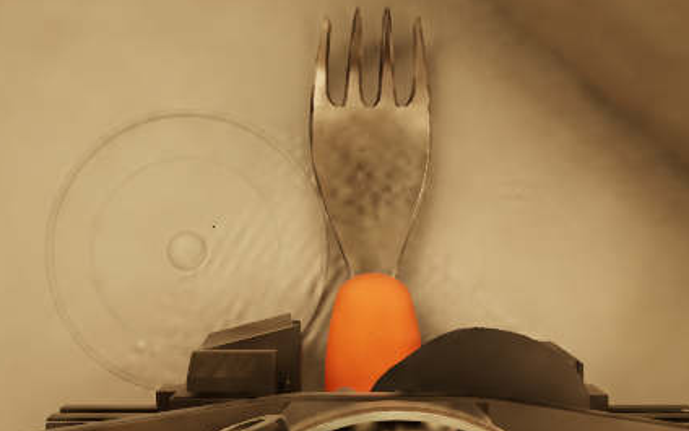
Q: So how far away from us is the fork @ (381, 171) in this picture?
A) 30.3 inches B) 7.9 inches C) 15.5 inches
A: B) 7.9 inches
Q: camera to the point at (212, 166) distance pls
A) 8.0 inches B) 2.8 inches C) 4.8 inches
A: A) 8.0 inches
Q: how far between the point at (420, 160) and the fork @ (381, 171)
Give it in inches.
A: 0.3 inches
